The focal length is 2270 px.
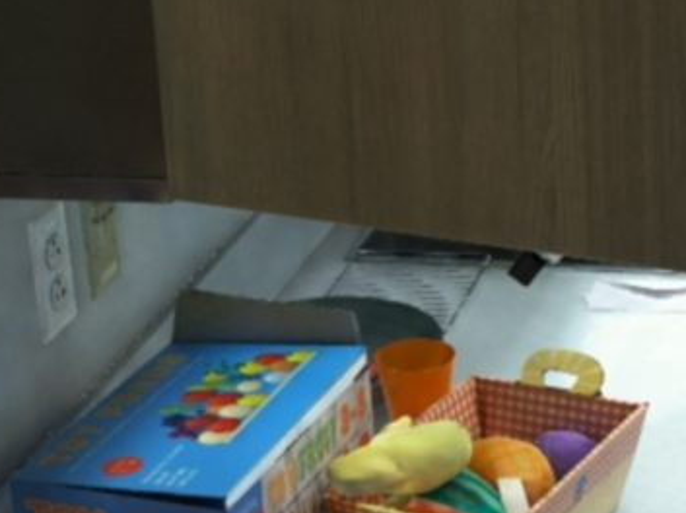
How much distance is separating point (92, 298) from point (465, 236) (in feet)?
2.910

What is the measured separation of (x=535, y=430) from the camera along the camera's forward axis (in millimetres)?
2082

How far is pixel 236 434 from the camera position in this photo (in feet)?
6.095

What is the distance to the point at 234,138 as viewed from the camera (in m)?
1.374

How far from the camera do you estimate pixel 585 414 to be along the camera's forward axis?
2.056 metres

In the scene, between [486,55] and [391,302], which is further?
[391,302]

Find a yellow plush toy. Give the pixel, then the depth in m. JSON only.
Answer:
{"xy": [411, 467], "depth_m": 1.882}

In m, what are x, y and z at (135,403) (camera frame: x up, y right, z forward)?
(-0.126, -0.178, 1.949)

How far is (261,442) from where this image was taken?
183.8cm

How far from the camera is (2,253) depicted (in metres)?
1.957

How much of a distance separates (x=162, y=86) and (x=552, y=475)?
0.712m

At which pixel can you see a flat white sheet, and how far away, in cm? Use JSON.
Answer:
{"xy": [677, 290], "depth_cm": 252.8}

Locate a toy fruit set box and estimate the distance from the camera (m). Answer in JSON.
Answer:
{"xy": [203, 490], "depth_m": 1.771}

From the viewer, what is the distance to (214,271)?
7.961 ft

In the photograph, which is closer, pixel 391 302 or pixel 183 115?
pixel 183 115

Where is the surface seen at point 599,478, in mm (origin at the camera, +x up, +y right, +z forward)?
(-194, 223, 1971)

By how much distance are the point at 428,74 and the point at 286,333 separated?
2.511 ft

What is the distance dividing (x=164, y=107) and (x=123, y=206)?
825 mm

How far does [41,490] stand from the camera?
6.001 ft
